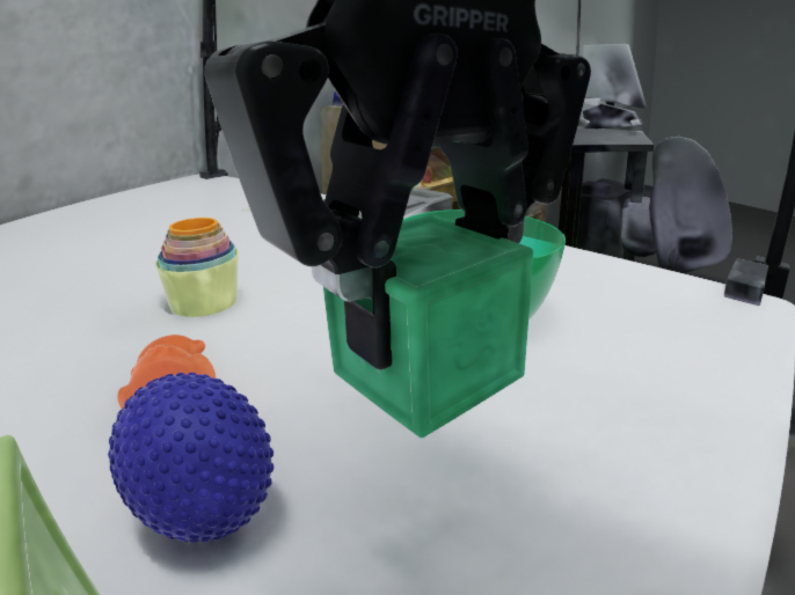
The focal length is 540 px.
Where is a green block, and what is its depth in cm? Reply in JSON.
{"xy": [468, 336], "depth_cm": 17.4}
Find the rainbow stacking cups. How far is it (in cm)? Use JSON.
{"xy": [202, 298], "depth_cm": 45.9}
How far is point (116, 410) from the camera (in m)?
0.322
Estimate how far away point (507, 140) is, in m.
0.167
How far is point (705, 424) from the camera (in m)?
0.345
